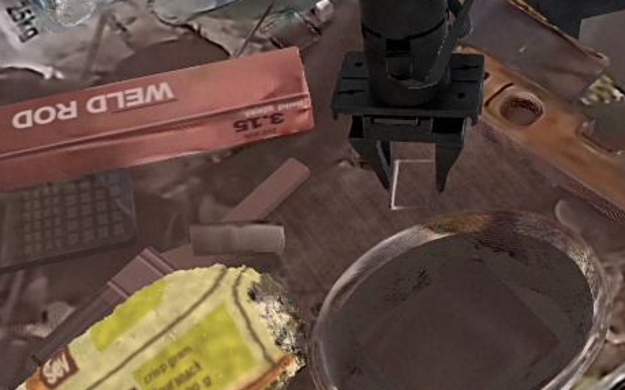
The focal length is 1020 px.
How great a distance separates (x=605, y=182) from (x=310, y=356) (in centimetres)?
28.6

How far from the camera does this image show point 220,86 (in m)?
0.860

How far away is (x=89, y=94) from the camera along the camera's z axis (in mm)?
870

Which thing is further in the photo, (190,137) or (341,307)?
(190,137)

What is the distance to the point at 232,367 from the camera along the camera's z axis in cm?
69.1

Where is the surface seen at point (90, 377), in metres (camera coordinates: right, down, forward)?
(-0.151, 0.124, 0.699)

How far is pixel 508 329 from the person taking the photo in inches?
27.00

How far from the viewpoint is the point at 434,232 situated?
0.715 m

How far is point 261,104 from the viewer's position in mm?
843

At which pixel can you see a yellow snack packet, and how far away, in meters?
(163,367), 0.696 meters

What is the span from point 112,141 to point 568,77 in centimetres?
38.5

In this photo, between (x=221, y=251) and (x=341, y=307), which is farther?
(x=221, y=251)

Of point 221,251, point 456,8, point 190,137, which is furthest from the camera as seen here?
point 190,137

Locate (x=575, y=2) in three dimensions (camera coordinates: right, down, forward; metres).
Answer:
(0.234, -0.172, 0.912)

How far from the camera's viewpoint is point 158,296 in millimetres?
718

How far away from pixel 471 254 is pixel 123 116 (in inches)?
12.24

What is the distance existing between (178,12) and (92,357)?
389 mm

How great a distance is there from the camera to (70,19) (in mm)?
974

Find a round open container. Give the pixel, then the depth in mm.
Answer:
[500,360], 672 mm
